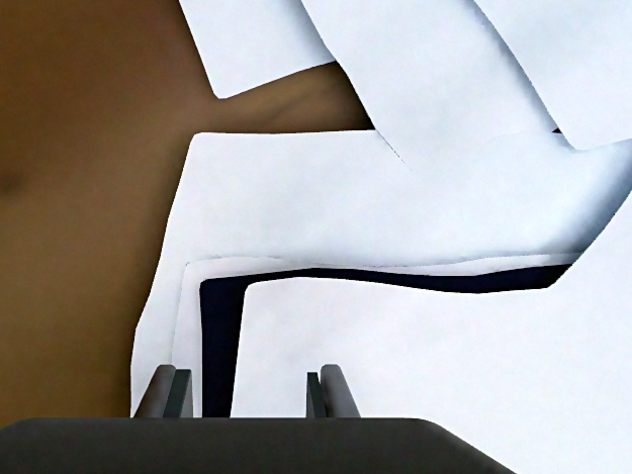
camera-to-point (x=280, y=354) distance = 0.131 m.
d(point (x=424, y=89), point (x=280, y=354)) = 0.081 m.
point (x=134, y=192) observed depth = 0.134 m.
range point (x=384, y=335) to point (x=70, y=217) = 0.086 m.
closer one (point (x=350, y=97), point (x=70, y=217)) = Point (x=70, y=217).
